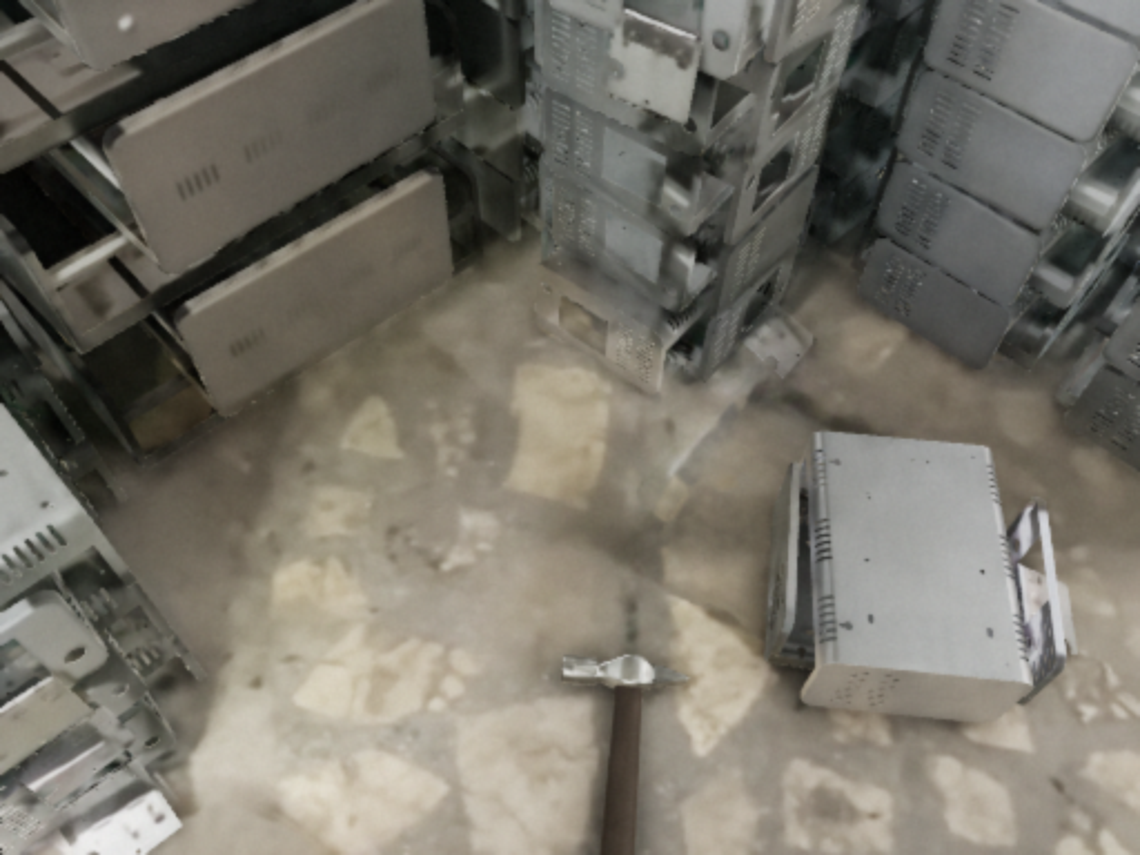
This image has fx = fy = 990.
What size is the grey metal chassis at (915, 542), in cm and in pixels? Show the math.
Actual size ≈ 27.4 cm
Edges: (914, 438), (917, 716)
Apparent size = √((917 - 914)² + (716 - 438)²) = 278 px
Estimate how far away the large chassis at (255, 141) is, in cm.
91.8
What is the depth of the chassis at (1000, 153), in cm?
103.9
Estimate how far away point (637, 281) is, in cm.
112.0
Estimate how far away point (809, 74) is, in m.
1.007
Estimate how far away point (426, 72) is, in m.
0.945
